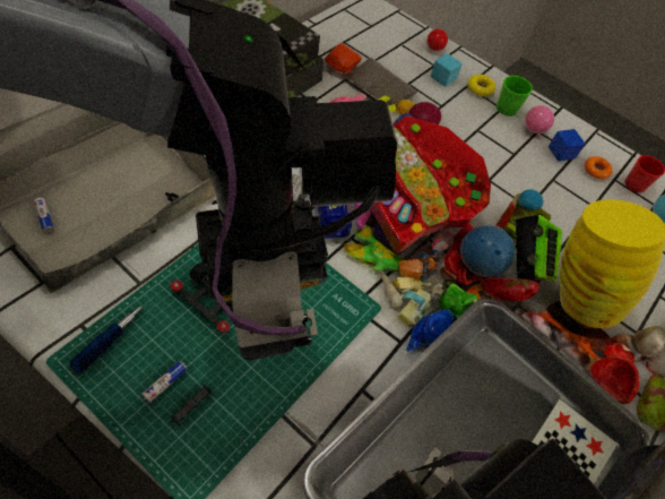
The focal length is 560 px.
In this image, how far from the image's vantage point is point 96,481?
4.006 feet

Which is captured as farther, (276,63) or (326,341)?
(326,341)

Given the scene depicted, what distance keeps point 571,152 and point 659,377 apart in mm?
354

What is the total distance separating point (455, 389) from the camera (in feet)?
2.00

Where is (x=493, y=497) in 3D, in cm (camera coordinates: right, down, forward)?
(7.1, 10.9, 24.1)

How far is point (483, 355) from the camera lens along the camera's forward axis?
2.092 ft

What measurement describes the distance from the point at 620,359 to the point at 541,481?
444 millimetres

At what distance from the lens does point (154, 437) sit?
546mm

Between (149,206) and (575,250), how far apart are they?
0.51m

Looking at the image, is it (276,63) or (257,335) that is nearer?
(276,63)

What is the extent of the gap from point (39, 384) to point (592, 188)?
106.3cm

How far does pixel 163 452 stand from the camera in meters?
0.54

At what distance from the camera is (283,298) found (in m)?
0.43

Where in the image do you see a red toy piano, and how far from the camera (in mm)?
(454, 172), 703 mm

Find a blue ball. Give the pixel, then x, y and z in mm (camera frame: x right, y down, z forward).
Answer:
(488,250), at (182, 1, 646)

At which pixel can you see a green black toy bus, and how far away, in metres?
[542,261], 0.667 metres

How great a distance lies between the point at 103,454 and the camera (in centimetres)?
125.5

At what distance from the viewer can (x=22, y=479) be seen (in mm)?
888

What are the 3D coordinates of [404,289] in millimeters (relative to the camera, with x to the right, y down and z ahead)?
(87, 48, 671)

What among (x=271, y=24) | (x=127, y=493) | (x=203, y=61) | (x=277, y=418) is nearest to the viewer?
(x=203, y=61)
